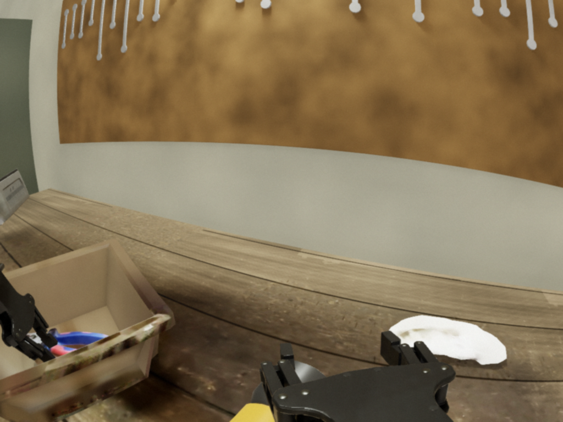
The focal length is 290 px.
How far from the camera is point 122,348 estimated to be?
0.914ft

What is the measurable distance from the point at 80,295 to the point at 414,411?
0.571 meters

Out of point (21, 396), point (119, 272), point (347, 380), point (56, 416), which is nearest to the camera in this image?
point (347, 380)

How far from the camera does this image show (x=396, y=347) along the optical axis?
0.158 meters

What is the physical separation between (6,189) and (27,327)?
0.563ft

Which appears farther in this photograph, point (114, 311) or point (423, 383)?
point (114, 311)

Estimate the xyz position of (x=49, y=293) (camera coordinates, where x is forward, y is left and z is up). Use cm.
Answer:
(39.8, 43.2, -15.4)

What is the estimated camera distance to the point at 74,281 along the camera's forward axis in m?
0.439

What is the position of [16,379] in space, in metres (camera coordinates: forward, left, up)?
(0.179, 0.291, -0.185)

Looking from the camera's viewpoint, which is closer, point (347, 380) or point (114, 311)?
point (347, 380)

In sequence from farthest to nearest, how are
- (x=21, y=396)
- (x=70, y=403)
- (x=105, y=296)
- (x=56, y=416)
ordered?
1. (x=105, y=296)
2. (x=70, y=403)
3. (x=56, y=416)
4. (x=21, y=396)

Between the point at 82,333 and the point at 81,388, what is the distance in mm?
104

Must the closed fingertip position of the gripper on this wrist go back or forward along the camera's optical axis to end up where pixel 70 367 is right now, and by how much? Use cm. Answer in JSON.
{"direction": "forward", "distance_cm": 5.0}

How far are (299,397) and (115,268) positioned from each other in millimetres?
466

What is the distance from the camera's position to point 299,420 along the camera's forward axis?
0.349 feet

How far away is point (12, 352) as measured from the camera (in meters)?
0.281

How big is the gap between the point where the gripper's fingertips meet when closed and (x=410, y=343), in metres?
0.301

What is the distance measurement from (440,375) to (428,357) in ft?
0.097

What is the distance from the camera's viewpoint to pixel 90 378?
0.297 meters

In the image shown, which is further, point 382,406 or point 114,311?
point 114,311

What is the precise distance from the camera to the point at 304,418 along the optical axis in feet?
0.346

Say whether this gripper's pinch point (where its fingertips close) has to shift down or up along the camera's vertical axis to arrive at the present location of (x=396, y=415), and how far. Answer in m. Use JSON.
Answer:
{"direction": "up", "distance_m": 0.017}

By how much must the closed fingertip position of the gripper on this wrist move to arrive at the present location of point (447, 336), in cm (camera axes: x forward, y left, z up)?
(20.9, -23.4, -11.0)

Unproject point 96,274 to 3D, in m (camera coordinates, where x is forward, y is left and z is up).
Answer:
(0.473, 0.361, -0.124)

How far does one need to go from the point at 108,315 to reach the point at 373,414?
0.527m

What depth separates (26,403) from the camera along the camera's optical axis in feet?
0.705

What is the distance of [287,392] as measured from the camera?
0.366 ft
